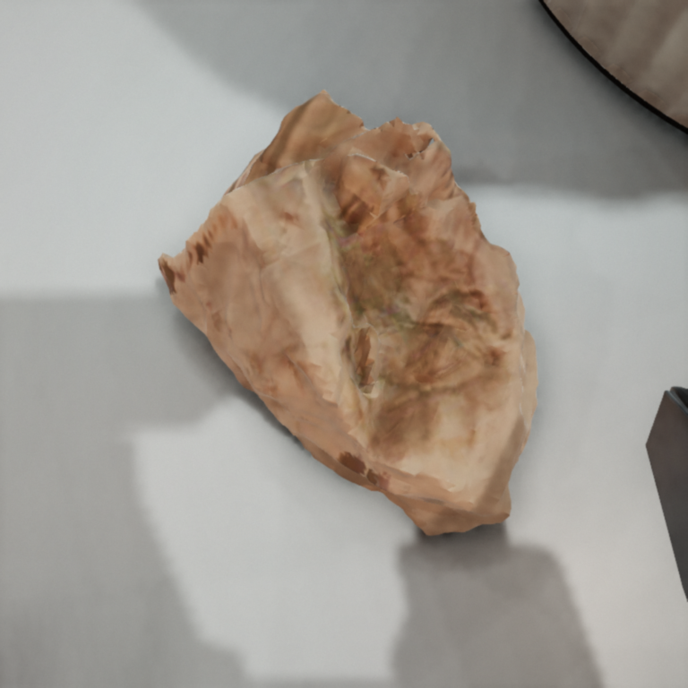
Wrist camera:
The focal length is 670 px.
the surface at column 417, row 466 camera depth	10.1 centimetres.
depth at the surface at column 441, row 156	10.0 centimetres.
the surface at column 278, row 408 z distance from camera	11.8 centimetres.
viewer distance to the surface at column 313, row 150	10.2 centimetres.
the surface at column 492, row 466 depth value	10.8 centimetres.
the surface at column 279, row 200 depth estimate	9.5 centimetres.
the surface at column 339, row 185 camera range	10.0 centimetres.
